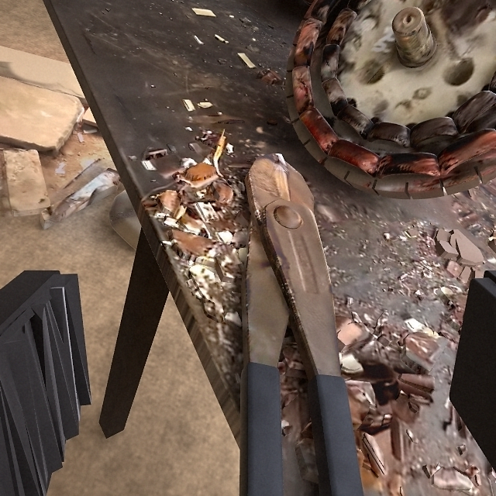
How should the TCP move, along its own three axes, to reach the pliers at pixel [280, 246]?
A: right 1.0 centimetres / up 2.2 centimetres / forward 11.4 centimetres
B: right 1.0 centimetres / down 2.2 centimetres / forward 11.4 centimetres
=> B
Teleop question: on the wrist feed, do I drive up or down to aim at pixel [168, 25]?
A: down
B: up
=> B
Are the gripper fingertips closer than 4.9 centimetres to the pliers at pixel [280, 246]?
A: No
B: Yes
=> A
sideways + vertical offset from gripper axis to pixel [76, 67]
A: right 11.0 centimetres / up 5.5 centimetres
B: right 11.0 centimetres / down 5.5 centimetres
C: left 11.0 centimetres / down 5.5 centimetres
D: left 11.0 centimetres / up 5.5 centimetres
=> D
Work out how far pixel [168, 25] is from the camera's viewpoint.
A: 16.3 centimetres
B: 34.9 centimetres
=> B
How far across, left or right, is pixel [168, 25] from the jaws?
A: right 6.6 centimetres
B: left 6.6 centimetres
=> B
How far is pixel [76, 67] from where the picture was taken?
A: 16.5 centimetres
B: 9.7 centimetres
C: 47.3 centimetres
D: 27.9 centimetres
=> D
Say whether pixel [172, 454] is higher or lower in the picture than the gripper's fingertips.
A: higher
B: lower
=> B
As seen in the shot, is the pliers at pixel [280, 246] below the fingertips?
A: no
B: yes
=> A
